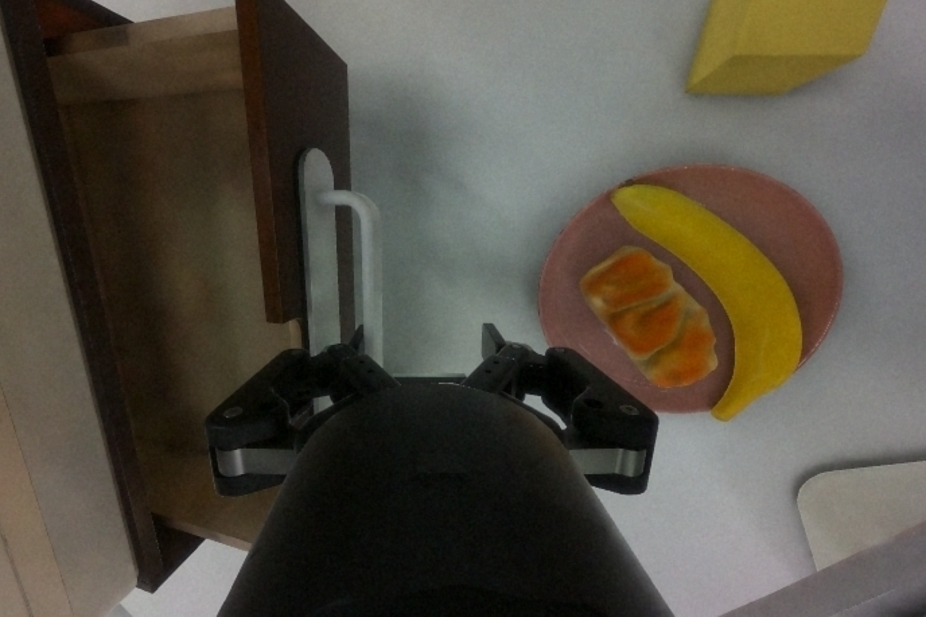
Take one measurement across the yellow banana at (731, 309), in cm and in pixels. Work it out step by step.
Real span: about 16.0 cm
Edges: (676, 191), (769, 391)
Span in the image = sqrt((769 - 676)^2 + (391 - 191)^2) = 221 px
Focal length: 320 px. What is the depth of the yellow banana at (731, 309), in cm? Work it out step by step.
Distance = focal length * real span / span in the image = 320 * 16.0 / 221 = 23.2 cm
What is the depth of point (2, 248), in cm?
14.2
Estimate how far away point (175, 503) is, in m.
0.253
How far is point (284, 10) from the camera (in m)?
0.140
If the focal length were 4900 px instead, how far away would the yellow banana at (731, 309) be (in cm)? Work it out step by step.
Distance = focal length * real span / span in the image = 4900 * 16.0 / 221 = 354.8 cm
